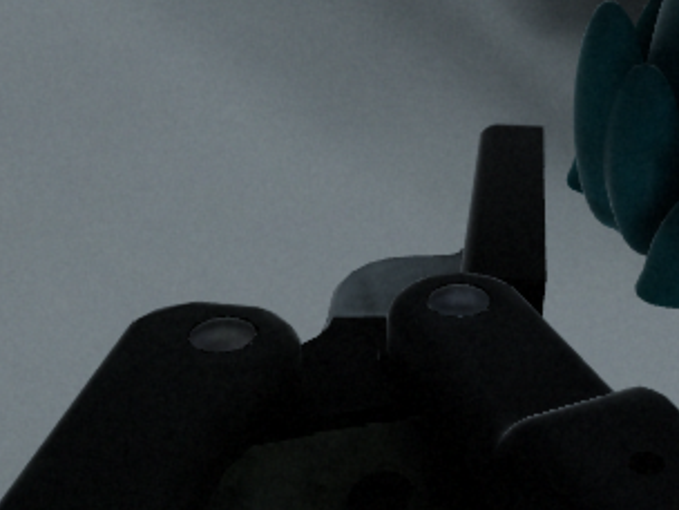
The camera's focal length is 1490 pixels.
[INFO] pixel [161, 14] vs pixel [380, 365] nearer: Pixel [380, 365].
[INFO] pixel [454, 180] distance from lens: 0.26 meters.
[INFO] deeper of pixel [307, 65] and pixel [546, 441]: Pixel [307, 65].
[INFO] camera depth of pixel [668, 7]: 0.19 meters.
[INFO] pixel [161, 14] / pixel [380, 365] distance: 0.13 meters.
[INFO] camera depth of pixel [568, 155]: 0.25 meters.
